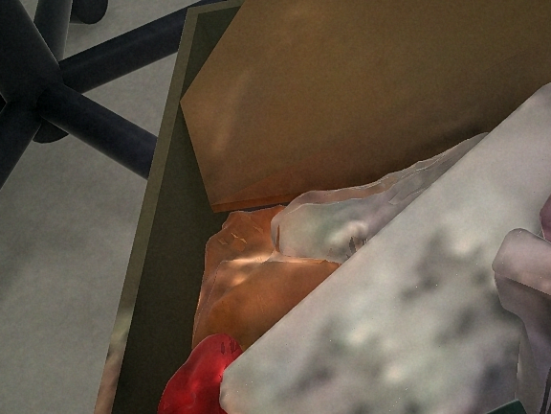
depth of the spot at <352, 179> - 36.0 cm.
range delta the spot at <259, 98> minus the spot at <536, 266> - 10.8 cm.
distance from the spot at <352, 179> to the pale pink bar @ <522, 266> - 10.2 cm.
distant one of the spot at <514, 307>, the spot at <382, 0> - The spot at <382, 0>.
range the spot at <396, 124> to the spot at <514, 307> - 9.7 cm.
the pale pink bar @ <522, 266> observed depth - 26.9 cm.
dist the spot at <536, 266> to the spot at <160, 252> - 13.3 cm.
